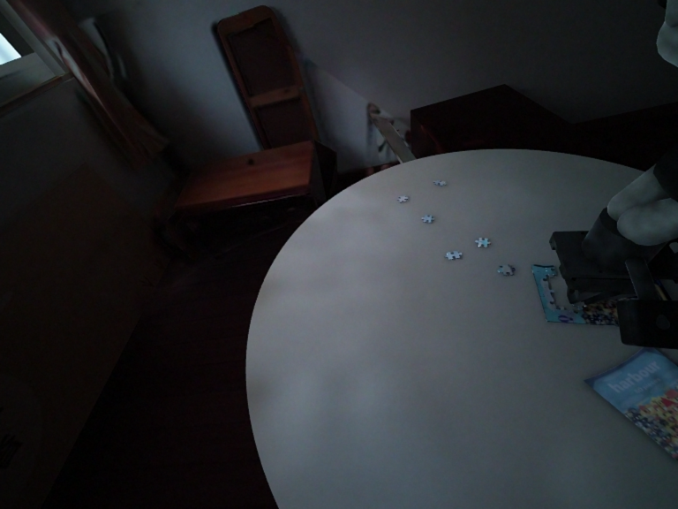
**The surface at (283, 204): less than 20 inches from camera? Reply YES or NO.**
NO

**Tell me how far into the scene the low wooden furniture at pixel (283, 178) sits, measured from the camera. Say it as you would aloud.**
Fifty-four inches

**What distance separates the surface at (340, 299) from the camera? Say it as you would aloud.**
Nineteen inches

